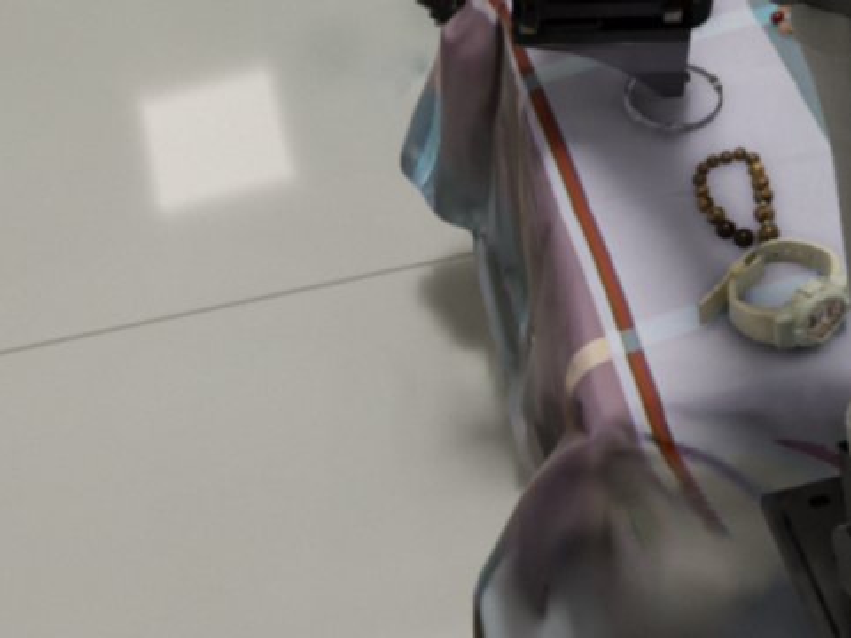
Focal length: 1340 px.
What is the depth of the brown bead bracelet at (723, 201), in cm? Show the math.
Physical span ≈ 4.2 cm
Edges: (698, 209), (769, 189)
Span in the image = √((769 − 698)² + (209 − 189)²) = 74 px
Depth = focal length × physical span / span in the image = 1340 × 4.2 / 74 = 76.1 cm
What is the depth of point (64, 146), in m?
1.490
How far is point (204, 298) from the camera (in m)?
1.346
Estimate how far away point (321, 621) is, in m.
1.144
